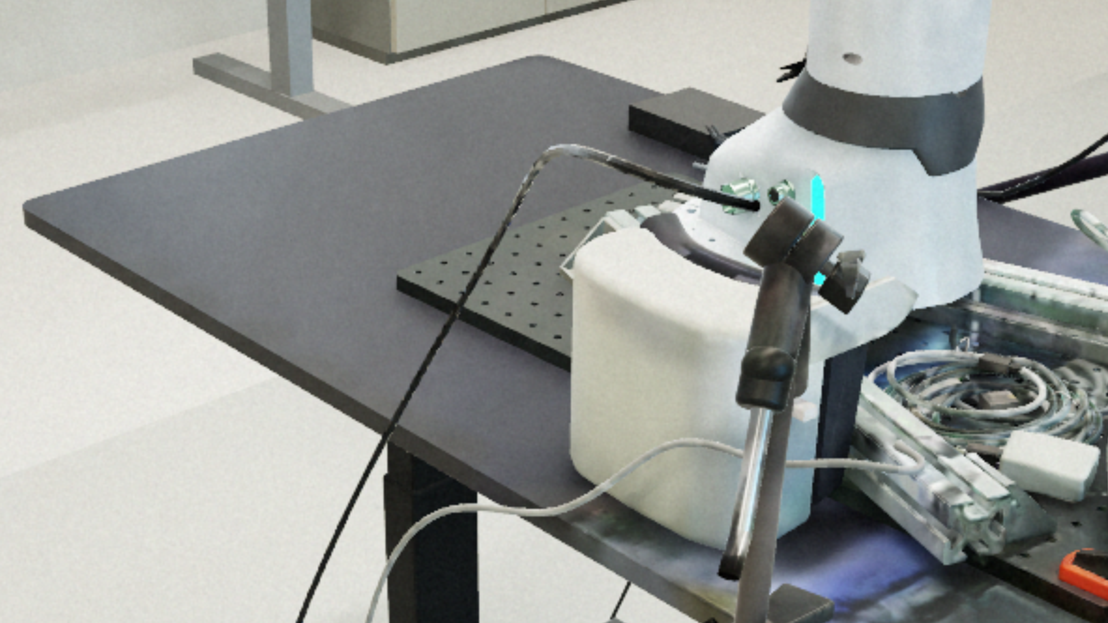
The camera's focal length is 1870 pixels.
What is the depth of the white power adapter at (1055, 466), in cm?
106.3
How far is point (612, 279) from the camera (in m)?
1.075
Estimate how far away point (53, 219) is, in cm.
155.9
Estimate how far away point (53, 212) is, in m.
1.573
